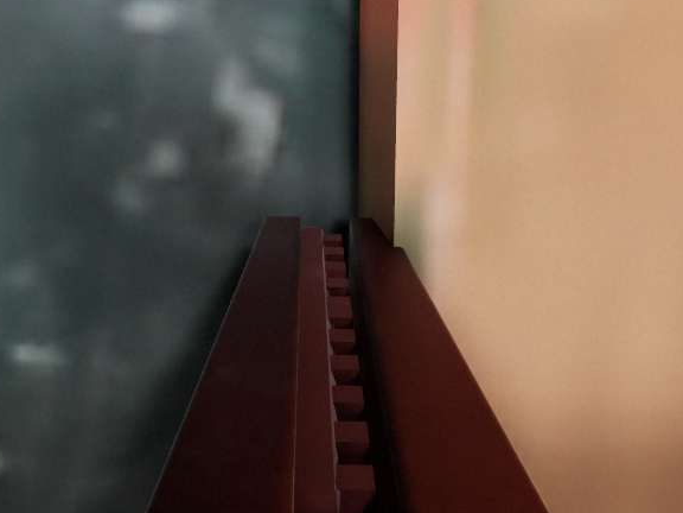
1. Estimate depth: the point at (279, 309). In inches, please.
2.1
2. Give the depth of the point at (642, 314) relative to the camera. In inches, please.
2.9
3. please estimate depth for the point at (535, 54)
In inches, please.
2.5
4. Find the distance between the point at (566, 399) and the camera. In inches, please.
2.9
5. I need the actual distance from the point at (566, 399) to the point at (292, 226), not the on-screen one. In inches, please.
1.3
